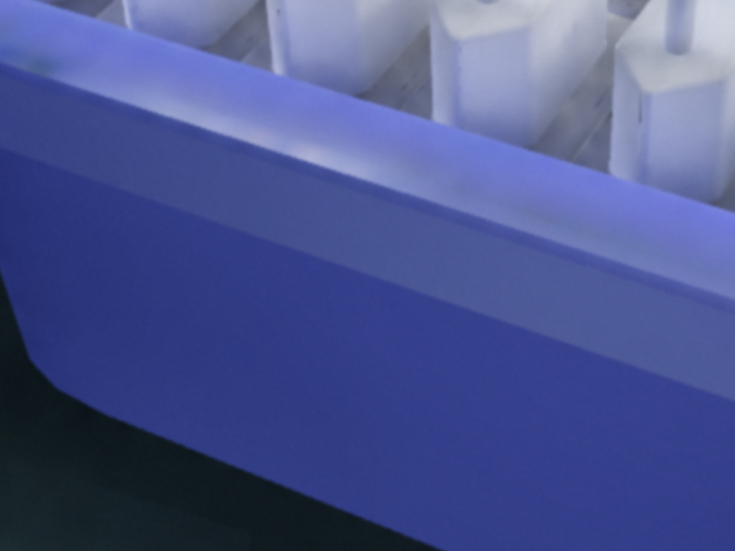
### Give the depth of the point at (366, 446) relative to the camera. Report lengths in inches.
9.7 in.

### The point at (707, 383) and the point at (580, 2): distance? Report lengths in inches.
2.4 in.

### Which one is more in the foreground, the point at (707, 383) or the point at (291, 452)?
The point at (707, 383).

### Depth of the point at (540, 213) from the viewer? Report lengths in inches.
7.3 in.

### Estimate the camera's range to the point at (370, 66). Report lengths in inches.
9.1 in.

### Is distance camera to the point at (580, 2) smaller than 3.6 in?
No.

